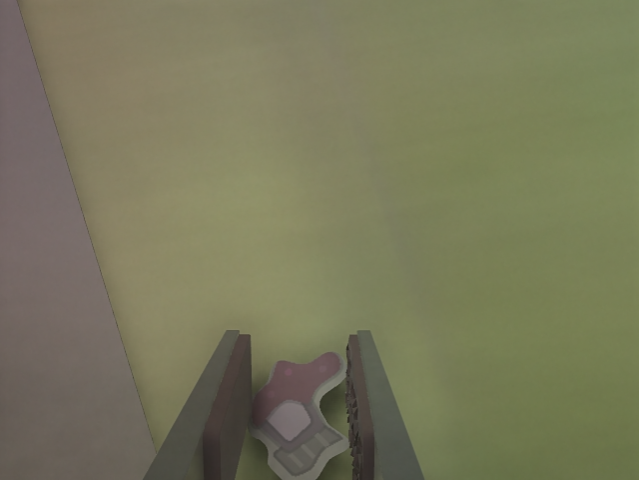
1. Report the depth value at the toadstool sticker near x=282, y=425.
6.7 inches
2. farther from camera: pixel x=276, y=393 or pixel x=231, y=472?
pixel x=276, y=393
3. Does pixel x=203, y=382 fall at a range of less than 8 inches from the camera? (yes/no)
yes
4. Taking depth into account, what's the distance between pixel x=22, y=135 and the toadstool sticker near x=282, y=425?
5.3 inches
